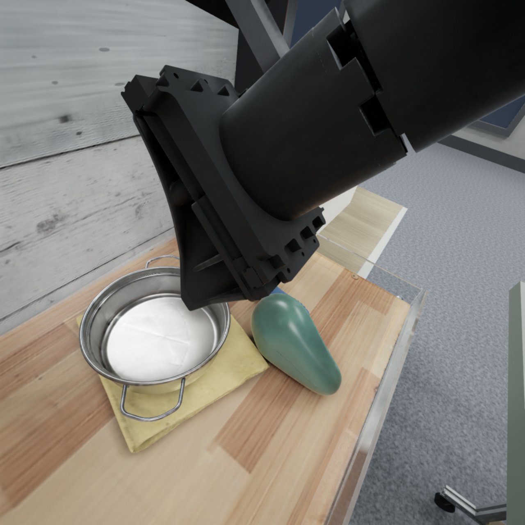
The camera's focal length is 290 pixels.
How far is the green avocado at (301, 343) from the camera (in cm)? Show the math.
True size ≈ 4.3 cm
Opposite edges: (269, 361), (319, 334)
Size in the image = sqrt((319 - 269)^2 + (361 - 334)^2) = 57 px
Distance from the camera = focal length * true size / size in the image = 290 * 4.3 / 57 = 21.9 cm
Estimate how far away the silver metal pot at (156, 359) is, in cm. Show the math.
True size ≈ 9.6 cm
Opposite edges: (101, 290), (197, 378)
Size in the image = sqrt((197 - 101)^2 + (378 - 290)^2) = 130 px
Distance from the camera = focal length * true size / size in the image = 290 * 9.6 / 130 = 21.4 cm
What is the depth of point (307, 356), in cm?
20.2
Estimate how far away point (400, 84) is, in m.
0.080
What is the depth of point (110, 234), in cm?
25.6
